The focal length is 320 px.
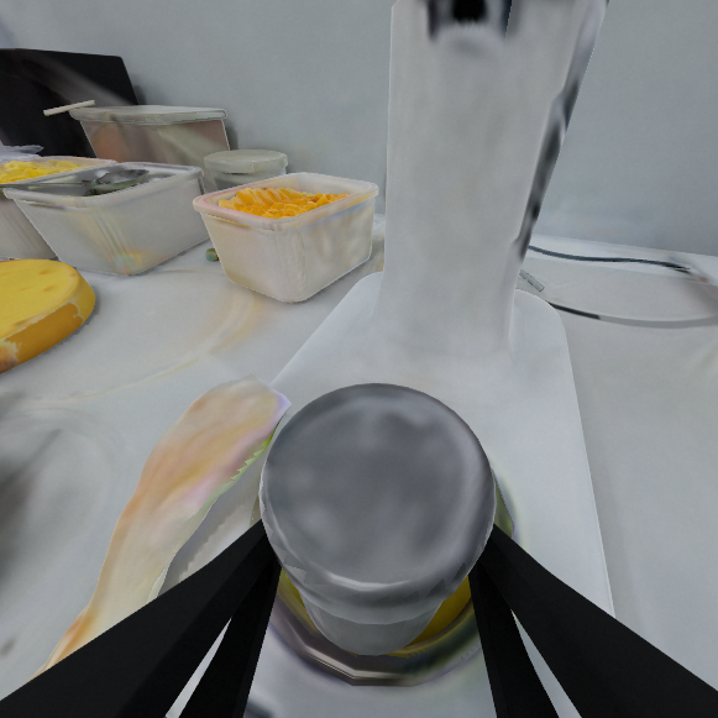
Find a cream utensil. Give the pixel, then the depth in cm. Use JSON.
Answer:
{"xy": [247, 402], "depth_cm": 17.2}

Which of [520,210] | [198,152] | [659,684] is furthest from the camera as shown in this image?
[198,152]

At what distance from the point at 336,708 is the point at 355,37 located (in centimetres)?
76.6

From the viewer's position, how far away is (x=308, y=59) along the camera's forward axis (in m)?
0.563

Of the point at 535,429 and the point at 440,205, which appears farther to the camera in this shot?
the point at 535,429

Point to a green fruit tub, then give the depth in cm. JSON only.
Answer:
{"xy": [132, 237], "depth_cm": 44.5}

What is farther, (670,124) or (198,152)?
(198,152)

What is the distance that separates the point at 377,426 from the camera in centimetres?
9.1

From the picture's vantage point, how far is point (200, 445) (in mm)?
158

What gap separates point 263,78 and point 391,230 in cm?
62.8

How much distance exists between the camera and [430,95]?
151 mm

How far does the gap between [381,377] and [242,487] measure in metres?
0.115

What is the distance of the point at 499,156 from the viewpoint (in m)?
0.154

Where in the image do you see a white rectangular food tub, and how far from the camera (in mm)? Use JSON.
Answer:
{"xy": [316, 236], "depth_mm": 373}

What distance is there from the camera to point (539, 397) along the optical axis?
0.220m

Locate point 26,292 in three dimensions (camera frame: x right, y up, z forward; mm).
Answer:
(-359, 74, 373)

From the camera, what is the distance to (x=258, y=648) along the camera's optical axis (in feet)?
0.279

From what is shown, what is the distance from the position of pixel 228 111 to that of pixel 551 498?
86.1cm

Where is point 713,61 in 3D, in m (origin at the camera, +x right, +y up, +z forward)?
(0.468, 0.392, 0.382)

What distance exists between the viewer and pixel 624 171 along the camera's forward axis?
0.480 meters
